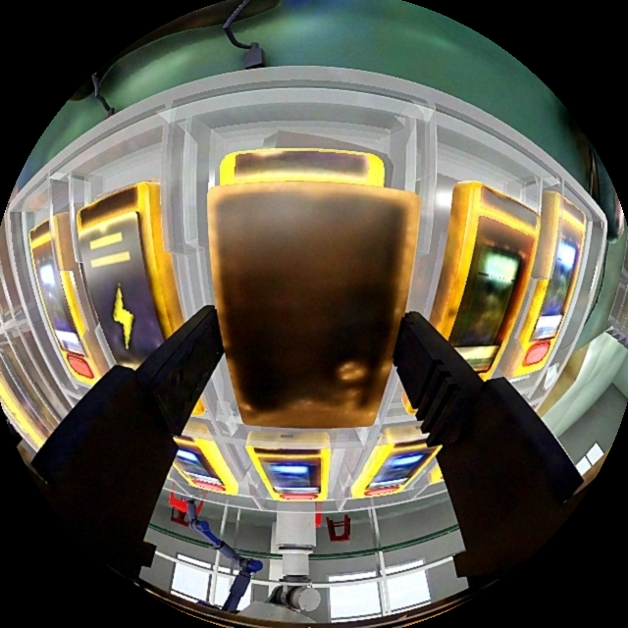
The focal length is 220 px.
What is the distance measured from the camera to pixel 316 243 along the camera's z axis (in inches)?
2.11

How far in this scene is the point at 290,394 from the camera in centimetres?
7.5

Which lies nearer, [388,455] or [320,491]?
[388,455]

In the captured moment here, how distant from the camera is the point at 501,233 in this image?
7.2cm

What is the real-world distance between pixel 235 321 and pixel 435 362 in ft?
0.176

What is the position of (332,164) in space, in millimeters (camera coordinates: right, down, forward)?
(6, -50, 63)

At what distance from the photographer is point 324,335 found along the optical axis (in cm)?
6.5

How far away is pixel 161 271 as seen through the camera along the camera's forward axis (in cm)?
8.0

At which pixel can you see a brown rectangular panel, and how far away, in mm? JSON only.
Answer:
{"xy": [299, 275], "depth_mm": 57}

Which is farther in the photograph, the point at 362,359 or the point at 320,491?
the point at 320,491

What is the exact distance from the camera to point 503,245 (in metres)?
0.074

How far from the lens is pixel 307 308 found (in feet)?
0.200

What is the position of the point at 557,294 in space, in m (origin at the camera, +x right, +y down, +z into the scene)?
(0.162, -0.013, 0.085)

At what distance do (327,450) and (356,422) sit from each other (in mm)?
68

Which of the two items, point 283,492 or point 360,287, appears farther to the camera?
point 283,492

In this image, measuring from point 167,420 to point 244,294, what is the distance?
0.123 ft

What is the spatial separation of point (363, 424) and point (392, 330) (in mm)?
45

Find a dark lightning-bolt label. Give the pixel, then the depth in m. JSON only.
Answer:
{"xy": [121, 235], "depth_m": 0.066}

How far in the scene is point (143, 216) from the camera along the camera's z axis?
0.067m
